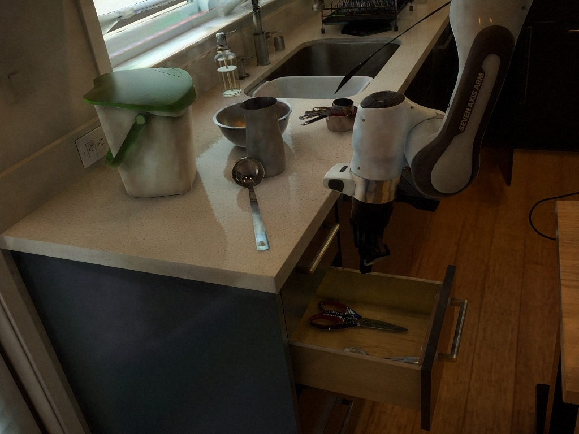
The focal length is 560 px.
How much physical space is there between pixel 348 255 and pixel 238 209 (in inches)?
13.99

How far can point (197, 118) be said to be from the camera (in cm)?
163.1

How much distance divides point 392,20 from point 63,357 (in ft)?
5.566

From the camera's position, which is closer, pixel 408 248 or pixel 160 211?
pixel 160 211

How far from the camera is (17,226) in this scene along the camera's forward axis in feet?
3.891

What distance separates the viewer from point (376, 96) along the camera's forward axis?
90.7 cm

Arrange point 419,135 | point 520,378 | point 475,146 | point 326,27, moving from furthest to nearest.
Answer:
point 326,27 > point 520,378 > point 419,135 > point 475,146

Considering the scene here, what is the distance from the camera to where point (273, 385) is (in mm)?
1115

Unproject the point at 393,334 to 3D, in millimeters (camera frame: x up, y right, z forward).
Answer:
(-254, 225, 1217)

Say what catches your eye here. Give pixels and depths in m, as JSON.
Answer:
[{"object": "compost bin", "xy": [159, 125], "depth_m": 1.109}, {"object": "stacked measuring cups", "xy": [342, 122], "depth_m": 1.397}, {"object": "dish rack", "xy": [380, 15], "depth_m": 2.349}, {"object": "metal container", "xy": [266, 151], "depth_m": 1.209}, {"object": "scissors", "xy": [342, 320], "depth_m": 1.256}, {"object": "steel ladle", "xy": [251, 169], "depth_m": 1.231}]

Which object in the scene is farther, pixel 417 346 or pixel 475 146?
pixel 417 346

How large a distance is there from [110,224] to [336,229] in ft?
1.517

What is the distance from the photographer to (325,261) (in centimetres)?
123.0

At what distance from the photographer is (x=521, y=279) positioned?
2.257m

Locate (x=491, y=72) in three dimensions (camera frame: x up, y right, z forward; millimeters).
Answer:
(201, 280, 785)

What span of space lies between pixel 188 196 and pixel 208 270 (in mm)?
279

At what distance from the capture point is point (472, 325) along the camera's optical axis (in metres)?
2.068

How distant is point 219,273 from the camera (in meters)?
0.976
